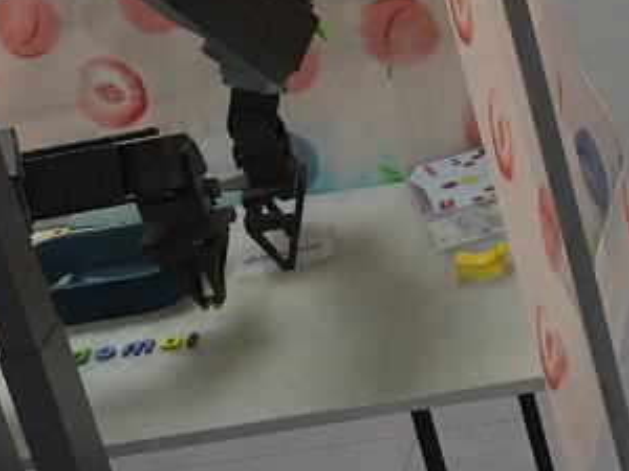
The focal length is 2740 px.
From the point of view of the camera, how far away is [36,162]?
2.963m

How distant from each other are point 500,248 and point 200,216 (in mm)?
341

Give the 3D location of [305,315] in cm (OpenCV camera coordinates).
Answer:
(-1.1, 9.1, 313.3)

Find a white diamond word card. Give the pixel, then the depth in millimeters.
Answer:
(313,250), 3293 millimeters

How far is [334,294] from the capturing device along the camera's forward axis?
3.164 m

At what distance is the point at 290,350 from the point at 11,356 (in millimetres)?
436

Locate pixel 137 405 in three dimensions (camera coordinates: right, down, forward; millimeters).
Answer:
(-195, 187, 3031)

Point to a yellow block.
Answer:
(493, 260)

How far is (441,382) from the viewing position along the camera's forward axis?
2885mm

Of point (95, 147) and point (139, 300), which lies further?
point (139, 300)

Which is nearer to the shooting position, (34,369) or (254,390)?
(34,369)

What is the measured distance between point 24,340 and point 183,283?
1.354ft

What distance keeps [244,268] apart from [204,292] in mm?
60

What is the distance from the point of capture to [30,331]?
2.699 m

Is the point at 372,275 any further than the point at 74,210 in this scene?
Yes

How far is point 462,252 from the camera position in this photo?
311.1cm

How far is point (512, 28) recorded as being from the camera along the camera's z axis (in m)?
2.559

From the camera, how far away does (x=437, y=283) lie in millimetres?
3115

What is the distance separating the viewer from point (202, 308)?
311.5 cm
